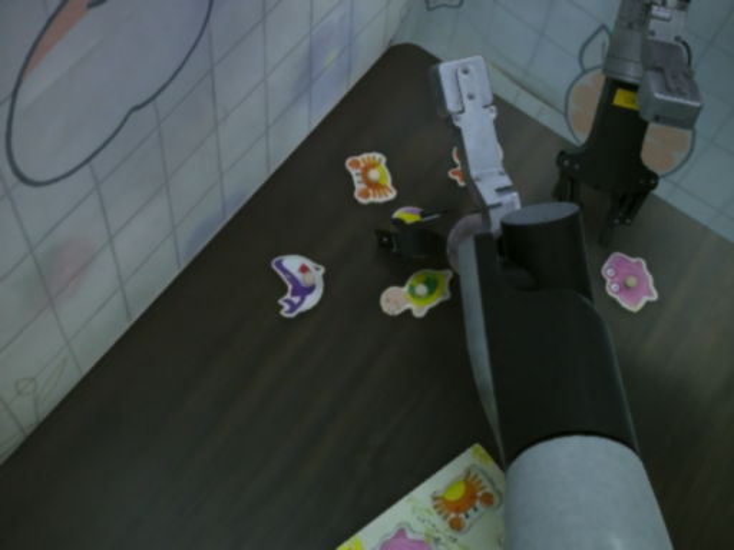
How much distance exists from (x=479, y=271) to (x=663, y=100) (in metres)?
0.196

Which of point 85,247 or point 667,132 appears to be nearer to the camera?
point 85,247

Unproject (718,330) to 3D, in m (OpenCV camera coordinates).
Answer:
(0.350, 0.055, 0.972)

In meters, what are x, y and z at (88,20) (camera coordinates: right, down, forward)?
(-0.173, -0.158, 0.608)

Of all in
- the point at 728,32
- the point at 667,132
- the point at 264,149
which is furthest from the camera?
the point at 667,132

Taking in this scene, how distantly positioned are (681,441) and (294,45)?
1.681ft

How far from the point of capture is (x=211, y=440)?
855 millimetres

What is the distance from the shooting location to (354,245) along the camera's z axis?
3.156 ft

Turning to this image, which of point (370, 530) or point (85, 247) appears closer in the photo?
point (85, 247)

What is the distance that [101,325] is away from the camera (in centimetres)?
84.6

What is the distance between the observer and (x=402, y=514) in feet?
2.759

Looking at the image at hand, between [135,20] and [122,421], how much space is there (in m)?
0.364

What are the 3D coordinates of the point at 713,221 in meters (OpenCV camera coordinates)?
(0.449, -0.070, 1.269)

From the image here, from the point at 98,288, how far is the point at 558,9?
66.8 cm

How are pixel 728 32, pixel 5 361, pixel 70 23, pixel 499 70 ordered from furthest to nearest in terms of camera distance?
pixel 499 70 > pixel 728 32 > pixel 5 361 > pixel 70 23

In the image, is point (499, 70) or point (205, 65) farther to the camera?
point (499, 70)

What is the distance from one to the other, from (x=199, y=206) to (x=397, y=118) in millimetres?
259

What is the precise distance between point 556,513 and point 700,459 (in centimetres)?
45.4

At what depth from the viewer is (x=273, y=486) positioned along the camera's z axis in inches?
33.22

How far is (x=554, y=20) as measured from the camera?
118.7cm

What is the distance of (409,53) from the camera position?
1.081 m

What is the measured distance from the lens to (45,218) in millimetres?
684

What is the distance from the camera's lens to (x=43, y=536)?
801 millimetres
